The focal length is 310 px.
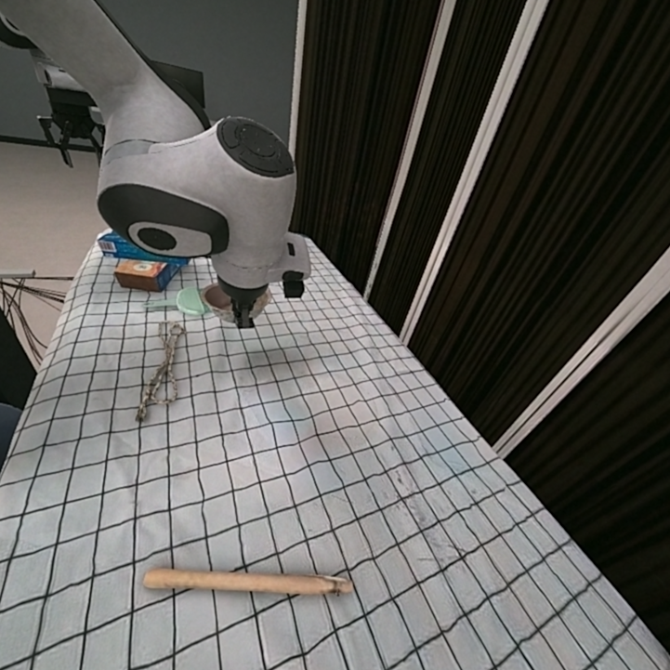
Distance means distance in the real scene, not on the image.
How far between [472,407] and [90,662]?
35.91 inches

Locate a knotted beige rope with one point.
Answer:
(142, 414)

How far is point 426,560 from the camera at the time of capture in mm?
402

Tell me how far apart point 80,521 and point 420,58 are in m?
1.521

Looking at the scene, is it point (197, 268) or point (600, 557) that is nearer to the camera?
point (600, 557)

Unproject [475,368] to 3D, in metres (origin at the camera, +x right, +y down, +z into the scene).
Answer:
(0.418, 0.100, 0.905)

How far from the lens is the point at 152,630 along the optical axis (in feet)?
1.033

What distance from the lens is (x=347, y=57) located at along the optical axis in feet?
3.669

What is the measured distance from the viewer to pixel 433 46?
3.533ft

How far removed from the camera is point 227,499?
1.402 feet

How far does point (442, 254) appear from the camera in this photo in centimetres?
97.0

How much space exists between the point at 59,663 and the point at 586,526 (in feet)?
2.775

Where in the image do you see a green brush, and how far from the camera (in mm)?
(187,303), 756 mm

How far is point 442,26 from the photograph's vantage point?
3.428 feet

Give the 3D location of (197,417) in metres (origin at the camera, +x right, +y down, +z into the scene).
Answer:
(-0.229, 0.139, 0.517)

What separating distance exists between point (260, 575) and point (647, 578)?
2.182 feet

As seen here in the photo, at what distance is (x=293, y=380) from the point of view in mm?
627

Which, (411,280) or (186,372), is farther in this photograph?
(411,280)

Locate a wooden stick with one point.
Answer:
(327, 582)
